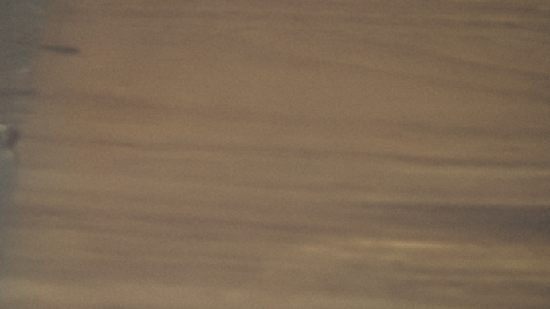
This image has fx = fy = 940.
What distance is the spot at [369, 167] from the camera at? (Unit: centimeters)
28.9
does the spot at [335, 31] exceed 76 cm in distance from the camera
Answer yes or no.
No
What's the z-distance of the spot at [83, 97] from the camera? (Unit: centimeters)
29.9
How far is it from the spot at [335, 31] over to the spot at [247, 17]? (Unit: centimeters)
3.0
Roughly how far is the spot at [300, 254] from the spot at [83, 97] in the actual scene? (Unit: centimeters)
8.7
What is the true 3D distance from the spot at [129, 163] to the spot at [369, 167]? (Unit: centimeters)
7.4
